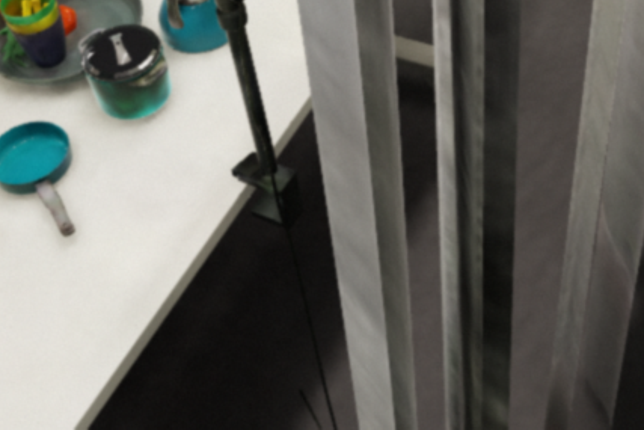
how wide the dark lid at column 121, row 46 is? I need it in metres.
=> 0.11 m.
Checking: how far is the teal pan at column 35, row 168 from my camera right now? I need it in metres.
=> 1.44 m.
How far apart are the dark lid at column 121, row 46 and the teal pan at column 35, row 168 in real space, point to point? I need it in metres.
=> 0.20 m.
